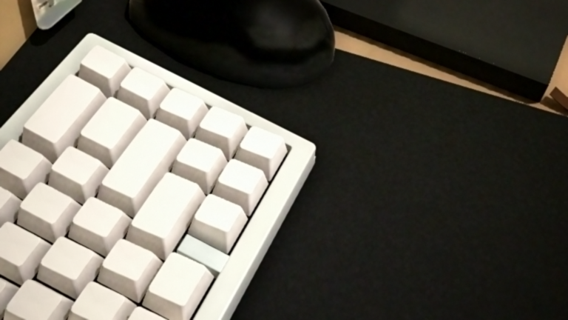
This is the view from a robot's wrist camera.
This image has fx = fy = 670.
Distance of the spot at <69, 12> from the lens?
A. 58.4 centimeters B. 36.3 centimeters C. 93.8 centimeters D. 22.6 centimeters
B. 36.3 centimeters
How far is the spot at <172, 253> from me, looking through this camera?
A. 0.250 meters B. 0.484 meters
A. 0.250 meters
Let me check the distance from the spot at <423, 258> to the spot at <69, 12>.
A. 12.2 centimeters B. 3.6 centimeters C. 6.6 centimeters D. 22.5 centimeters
D. 22.5 centimeters
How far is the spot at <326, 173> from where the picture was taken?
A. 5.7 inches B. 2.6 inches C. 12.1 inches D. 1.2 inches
C. 12.1 inches
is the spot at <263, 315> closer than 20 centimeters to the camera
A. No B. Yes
A. No
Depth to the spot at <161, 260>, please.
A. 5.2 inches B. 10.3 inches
B. 10.3 inches
